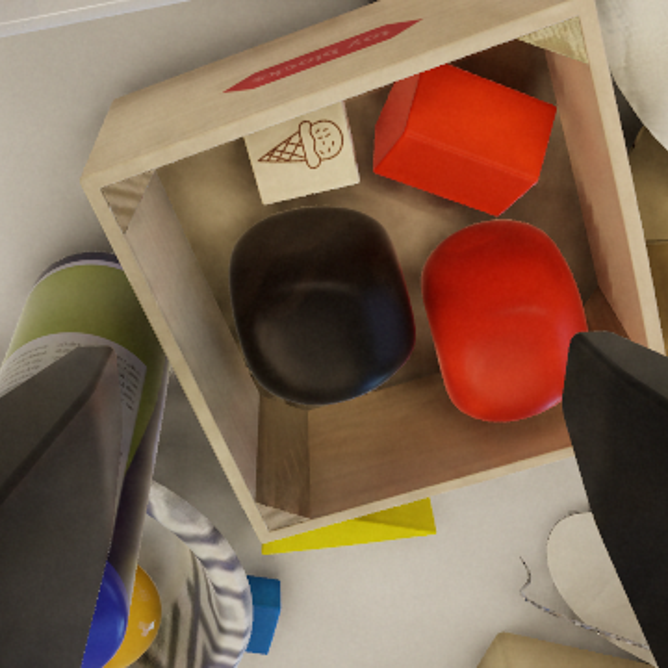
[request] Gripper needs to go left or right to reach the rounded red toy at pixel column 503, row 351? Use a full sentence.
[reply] The rounded red toy at pixel column 503, row 351 lies to the gripper's right.
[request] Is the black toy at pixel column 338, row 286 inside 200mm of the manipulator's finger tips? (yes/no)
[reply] yes
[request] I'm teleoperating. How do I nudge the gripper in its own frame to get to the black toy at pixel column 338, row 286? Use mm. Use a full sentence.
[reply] The fingertips will meet the black toy at pixel column 338, row 286 after a gripper-frame move of 13mm right, 57mm down and 152mm forward.
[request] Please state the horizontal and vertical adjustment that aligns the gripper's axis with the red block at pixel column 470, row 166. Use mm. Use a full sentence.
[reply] The in-plane displacement from the gripper axis to the red block at pixel column 470, row 166 amounts to 49mm right and 27mm down.
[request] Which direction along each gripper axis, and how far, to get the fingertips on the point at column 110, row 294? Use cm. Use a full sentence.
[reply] The fingertips will meet the point at column 110, row 294 after a gripper-frame move of 5.4cm left, 7.0cm down and 17.8cm forward.
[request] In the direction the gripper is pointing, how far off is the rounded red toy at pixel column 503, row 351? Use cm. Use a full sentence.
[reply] The along-axis distance from the fingertips to the rounded red toy at pixel column 503, row 351 works out to 15.1cm.
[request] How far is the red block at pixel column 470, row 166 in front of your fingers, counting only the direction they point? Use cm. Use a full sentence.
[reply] The approach-axis offset between the TCP and the red block at pixel column 470, row 166 is 16.2cm.
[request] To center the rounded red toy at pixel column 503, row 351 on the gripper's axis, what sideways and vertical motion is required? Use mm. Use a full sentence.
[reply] Aligning the claw with the rounded red toy at pixel column 503, row 351 in the gripper's own frame takes 61mm right and 78mm down.
